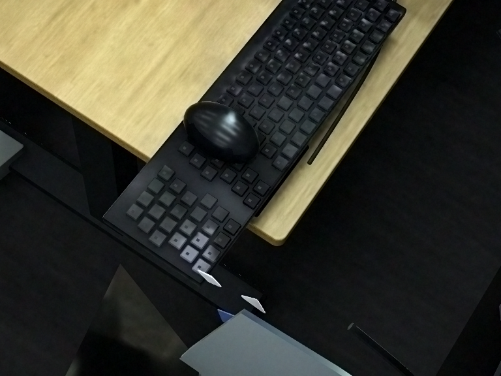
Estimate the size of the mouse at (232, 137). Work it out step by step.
Real span ~ 9.2 cm
Edges: (184, 113), (258, 150)
Span in the image = sqrt((258 - 184)**2 + (150 - 113)**2) = 83 px
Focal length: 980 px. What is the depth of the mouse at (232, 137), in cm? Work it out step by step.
Distance = focal length * real span / span in the image = 980 * 9.2 / 83 = 108.6 cm
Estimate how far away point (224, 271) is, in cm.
188.4
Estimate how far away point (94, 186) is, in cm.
174.4
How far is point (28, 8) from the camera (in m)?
1.243
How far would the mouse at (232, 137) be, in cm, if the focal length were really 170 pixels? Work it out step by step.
Distance = focal length * real span / span in the image = 170 * 9.2 / 83 = 18.8 cm
